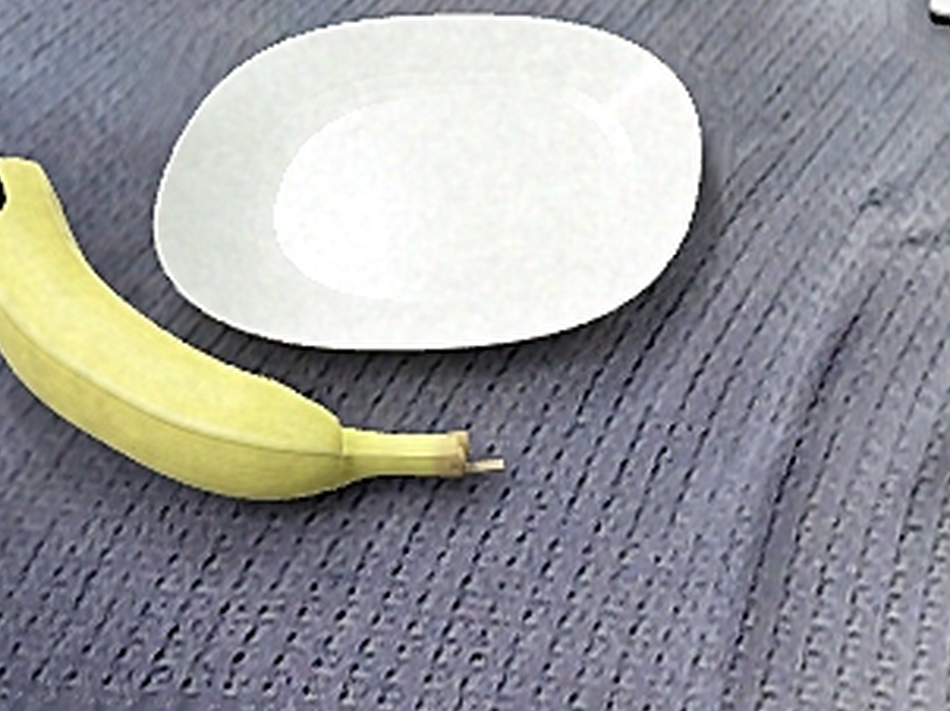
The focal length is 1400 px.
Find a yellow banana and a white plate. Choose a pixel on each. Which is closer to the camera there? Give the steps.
Yellow banana: at (102, 360), depth ≈ 44.0 cm
White plate: at (284, 206), depth ≈ 53.9 cm
Compare the depths: 44.0 < 53.9
Closer to the camera: yellow banana
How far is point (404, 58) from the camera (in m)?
0.59
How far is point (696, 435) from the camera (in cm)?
48.1
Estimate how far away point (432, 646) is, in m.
0.43
